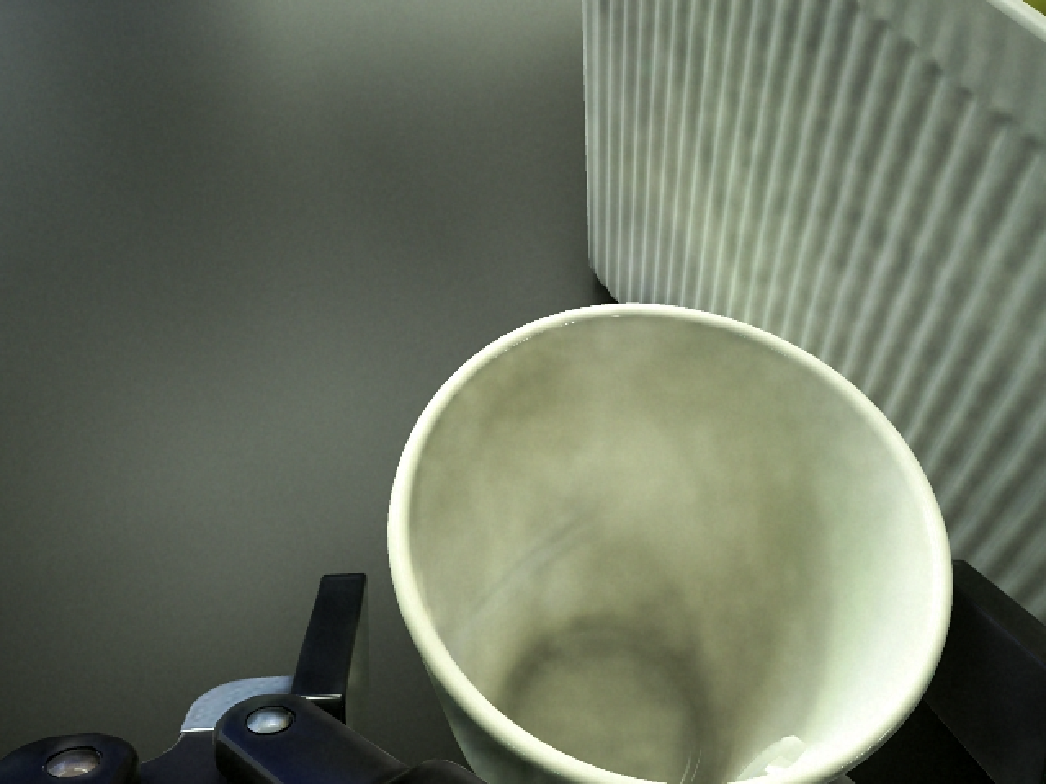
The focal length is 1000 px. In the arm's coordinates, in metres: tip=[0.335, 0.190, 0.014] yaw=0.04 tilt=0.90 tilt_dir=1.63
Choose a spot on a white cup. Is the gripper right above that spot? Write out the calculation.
White cup: at (705, 487)
Going straight down, the gripper lands at: (591, 728)
Offset right in the picture ≈ 0.020 m
Offset up in the picture ≈ 0.027 m
Picture right, in the arm's axes = (cos(yaw), sin(yaw)) = (cos(0.04), sin(0.04)) = (0.999, 0.040)
Picture up, in the arm's axes = (-sin(yaw), cos(yaw)) = (-0.040, 0.999)
Move = offset right × picture right + offset up × picture up = 0.020 × (0.999, 0.040) + 0.027 × (-0.040, 0.999) = (0.019, 0.028) m
Goal = tip + move = (0.335, 0.190) + (0.019, 0.028) = (0.354, 0.218) m
Distance to move = √(0.019² + 0.028²) = 0.034 m
Lined up (within 0.02 m)? 0.034 ≥ 0.02, so no
